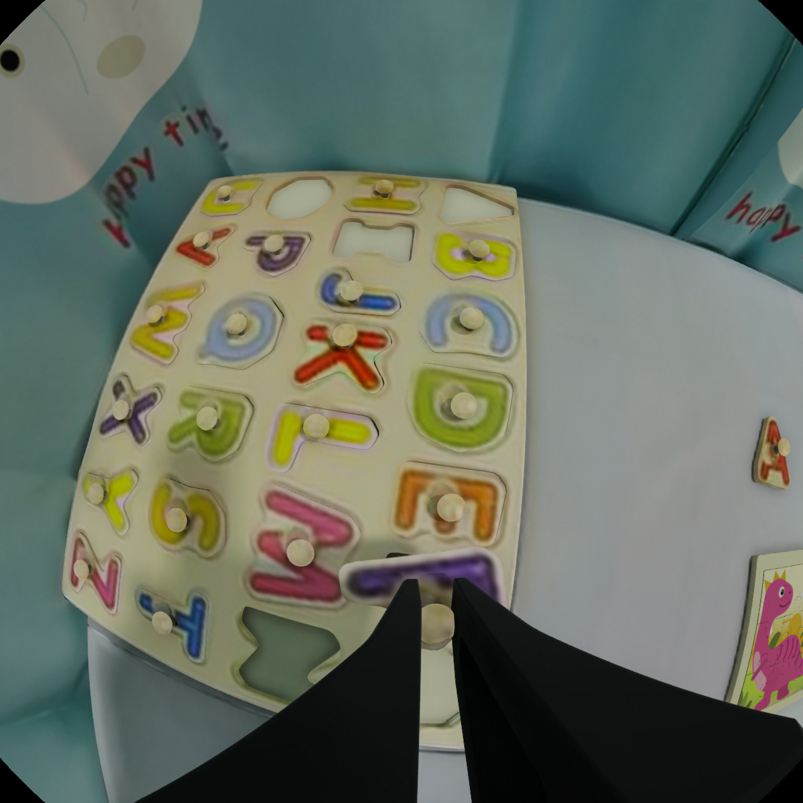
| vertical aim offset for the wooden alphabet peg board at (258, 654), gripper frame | Down by 62 mm |
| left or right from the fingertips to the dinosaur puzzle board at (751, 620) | Right |
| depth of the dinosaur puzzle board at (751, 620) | 104 mm |
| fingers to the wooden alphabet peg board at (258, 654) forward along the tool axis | 28 mm |
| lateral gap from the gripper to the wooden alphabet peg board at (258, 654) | Left by 66 mm |
